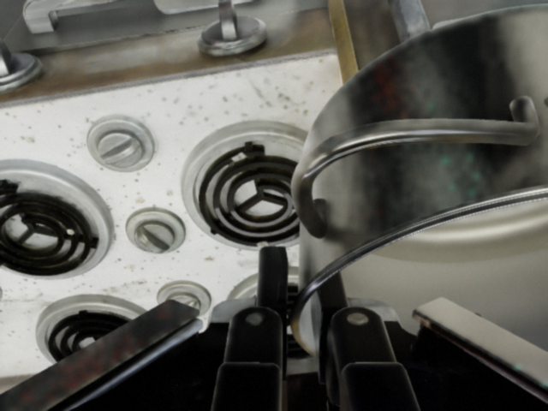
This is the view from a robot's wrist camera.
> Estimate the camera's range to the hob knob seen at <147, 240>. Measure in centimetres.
That's 54.1 centimetres.
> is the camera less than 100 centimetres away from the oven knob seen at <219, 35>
Yes
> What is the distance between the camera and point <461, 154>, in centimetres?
The camera is 13.0 centimetres from point <461, 154>.
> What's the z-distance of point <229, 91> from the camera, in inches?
It's about 18.5 inches away.
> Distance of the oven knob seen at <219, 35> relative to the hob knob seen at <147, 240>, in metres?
I'd say 0.184 metres.
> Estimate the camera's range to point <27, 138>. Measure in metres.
Estimated at 0.497 metres.
